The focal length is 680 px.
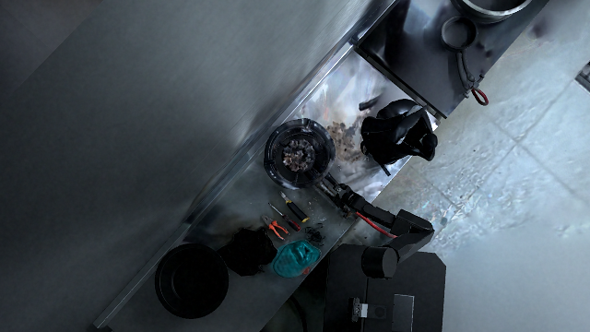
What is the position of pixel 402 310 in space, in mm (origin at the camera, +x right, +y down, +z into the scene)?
(445, 598, 2812)

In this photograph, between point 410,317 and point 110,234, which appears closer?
point 110,234

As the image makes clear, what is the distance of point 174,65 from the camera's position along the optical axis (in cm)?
180.9

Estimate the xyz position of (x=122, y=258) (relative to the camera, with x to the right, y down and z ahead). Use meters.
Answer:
(-0.718, 0.385, 2.820)

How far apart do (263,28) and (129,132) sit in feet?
1.92

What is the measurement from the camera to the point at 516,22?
351.7 centimetres

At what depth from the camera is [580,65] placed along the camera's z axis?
3.94 m

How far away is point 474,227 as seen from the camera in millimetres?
3790

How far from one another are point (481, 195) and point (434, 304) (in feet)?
2.36

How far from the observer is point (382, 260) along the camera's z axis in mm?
2720

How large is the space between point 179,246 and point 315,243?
0.66 meters

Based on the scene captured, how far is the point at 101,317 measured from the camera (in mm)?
3198

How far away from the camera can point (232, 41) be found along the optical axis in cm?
204.3

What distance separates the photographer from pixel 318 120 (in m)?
3.45

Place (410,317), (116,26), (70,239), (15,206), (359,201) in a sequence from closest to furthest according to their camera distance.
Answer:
(116,26) < (15,206) < (70,239) < (410,317) < (359,201)

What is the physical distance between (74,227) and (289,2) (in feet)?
3.25

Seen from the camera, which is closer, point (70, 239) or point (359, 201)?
point (70, 239)
